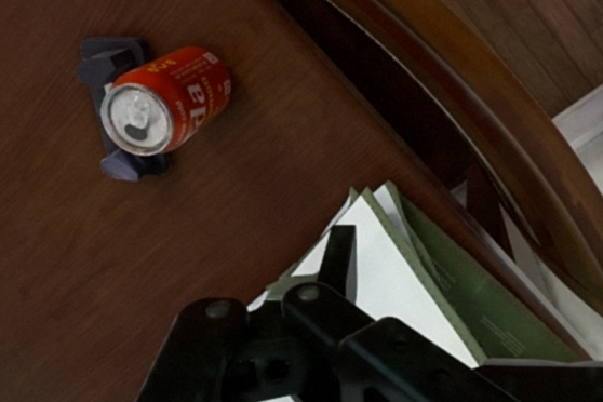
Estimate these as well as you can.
What's the remaining forward stroke to the red soda can seen at (172, 93)?
Answer:
In the pointing direction, the distance still to close between the jaws and the red soda can seen at (172, 93) is 8.7 inches.
is it lined up with point (517, 203) within 2 inches or not
Reply YES or NO.
Answer:
NO
Estimate how much forward motion is left before the fingertips come level with point (517, 203).
Answer:
Along the tool axis, point (517, 203) sits beyond the tool tip by 10.7 inches.
